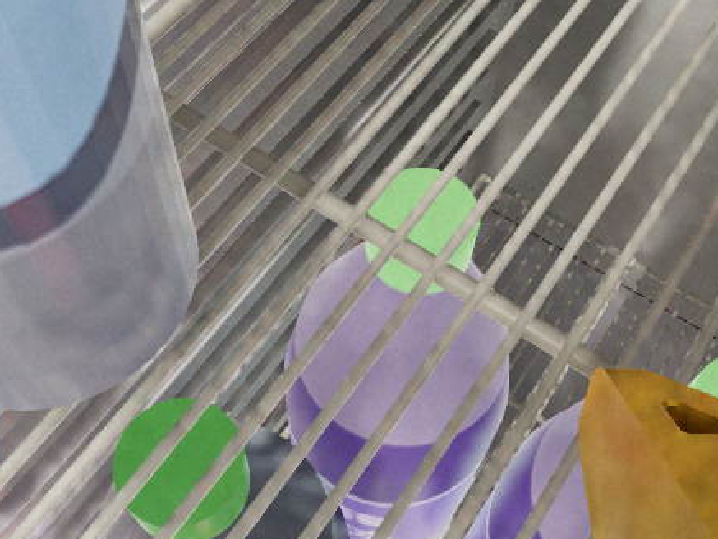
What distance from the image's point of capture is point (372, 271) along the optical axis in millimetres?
177

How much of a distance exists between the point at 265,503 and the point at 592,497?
67 millimetres

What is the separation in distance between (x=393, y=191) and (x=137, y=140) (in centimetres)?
14.5

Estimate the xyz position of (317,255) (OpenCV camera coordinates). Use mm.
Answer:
(-8, -3, 178)

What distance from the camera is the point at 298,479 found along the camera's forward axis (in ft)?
0.91

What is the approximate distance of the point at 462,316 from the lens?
0.565 ft

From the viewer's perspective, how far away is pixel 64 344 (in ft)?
0.44

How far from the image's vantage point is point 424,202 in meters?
0.18

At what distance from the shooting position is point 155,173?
0.13 m

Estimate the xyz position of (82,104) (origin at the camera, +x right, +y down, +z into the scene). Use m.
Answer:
(-0.032, -0.019, 0.101)

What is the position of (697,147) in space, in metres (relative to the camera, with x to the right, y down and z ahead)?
(0.073, -0.027, 0.194)

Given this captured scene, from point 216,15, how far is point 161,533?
12.0cm

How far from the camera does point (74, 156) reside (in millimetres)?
105

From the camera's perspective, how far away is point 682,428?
93mm

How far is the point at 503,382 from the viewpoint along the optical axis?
32.5cm

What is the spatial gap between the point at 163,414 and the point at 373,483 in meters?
0.14

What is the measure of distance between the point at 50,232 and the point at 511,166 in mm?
107
